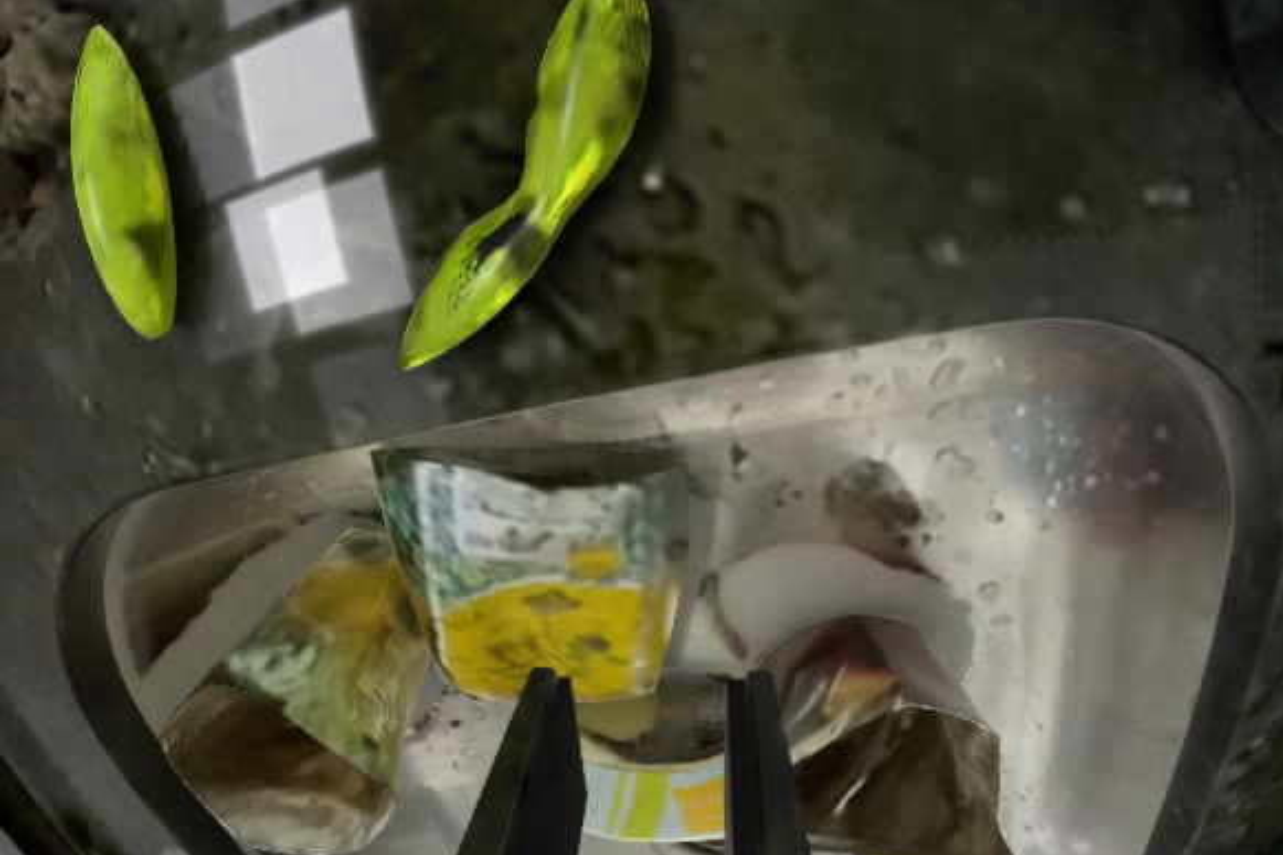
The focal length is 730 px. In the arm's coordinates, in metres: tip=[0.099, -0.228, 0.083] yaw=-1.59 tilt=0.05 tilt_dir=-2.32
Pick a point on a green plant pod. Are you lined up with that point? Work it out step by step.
Green plant pod: pixel (509, 241)
Going straight down, the gripper lands at: (666, 427)
Gap right in the picture ~ -0.018 m
Gap up in the picture ~ 0.078 m
Picture right, in the arm's axes = (cos(yaw), sin(yaw)) = (cos(-1.59), sin(-1.59)) = (-0.019, -1.000)
Picture up, in the arm's axes = (-sin(yaw), cos(yaw)) = (1.000, -0.019)
Move = gap right * picture right + gap up * picture up = -0.018 * (-0.019, -1.000) + 0.078 * (1.000, -0.019) = (0.078, 0.017) m
Goal = tip + move = (0.099, -0.228) + (0.078, 0.017) = (0.177, -0.211) m
Length of the move = sqrt(0.078**2 + 0.017**2) = 0.080 m
Lined up (within 0.02 m)? 0.080 >= 0.02, so no
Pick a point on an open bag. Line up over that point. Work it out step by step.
Open bag: pixel (266, 752)
Going straight down, the gripper lands at: (666, 427)
Gap right in the picture ~ -0.139 m
Gap up in the picture ~ -0.086 m
Picture right, in the arm's axes = (cos(yaw), sin(yaw)) = (cos(-1.59), sin(-1.59)) = (-0.019, -1.000)
Picture up, in the arm's axes = (-sin(yaw), cos(yaw)) = (1.000, -0.019)
Move = gap right * picture right + gap up * picture up = -0.139 * (-0.019, -1.000) + (-0.086) * (1.000, -0.019) = (-0.083, 0.141) m
Goal = tip + move = (0.099, -0.228) + (-0.083, 0.141) = (0.016, -0.087) m
Length of the move = sqrt((-0.083)**2 + 0.141**2) = 0.164 m
Lined up already (within 0.02 m)? 0.164 >= 0.02, so no
